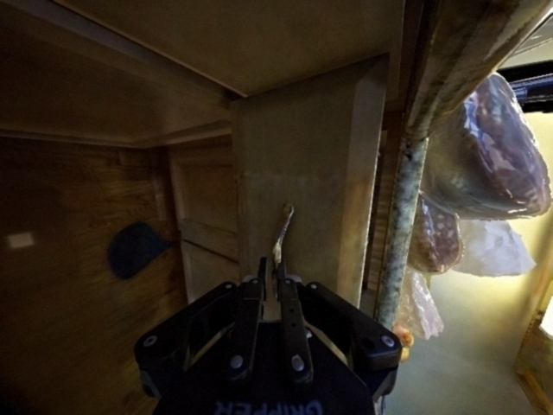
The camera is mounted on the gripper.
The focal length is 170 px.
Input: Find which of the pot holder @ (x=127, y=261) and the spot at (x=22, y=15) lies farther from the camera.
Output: the pot holder @ (x=127, y=261)
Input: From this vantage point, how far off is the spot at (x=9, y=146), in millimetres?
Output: ~463 mm
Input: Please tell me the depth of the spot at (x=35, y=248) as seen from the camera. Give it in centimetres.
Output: ~51.9 cm
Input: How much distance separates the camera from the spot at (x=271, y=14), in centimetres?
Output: ~8.8 cm
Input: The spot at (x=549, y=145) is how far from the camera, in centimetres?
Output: ~56.4 cm
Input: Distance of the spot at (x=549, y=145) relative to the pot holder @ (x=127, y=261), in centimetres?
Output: ~159.0 cm
